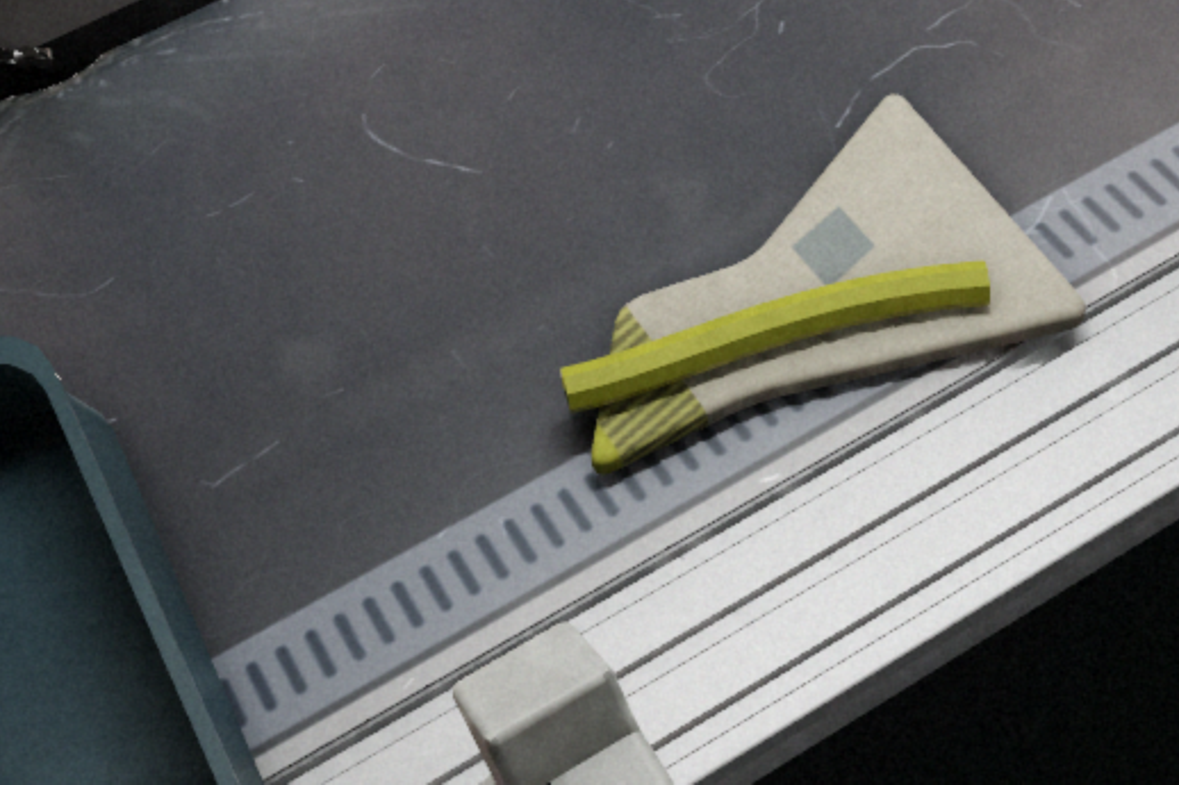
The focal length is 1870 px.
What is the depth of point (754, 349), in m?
0.717
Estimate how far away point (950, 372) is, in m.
0.725
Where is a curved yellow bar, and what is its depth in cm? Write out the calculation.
Position in the image: (909, 296)
Edges: (562, 385), (987, 273)
Apparent span = sqrt((987 - 562)**2 + (385 - 273)**2) = 440 px
Real span ~ 16.9 cm
Depth = focal length * real span / apparent span = 1870 * 16.9 / 440 = 71.8 cm
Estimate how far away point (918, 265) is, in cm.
74.3
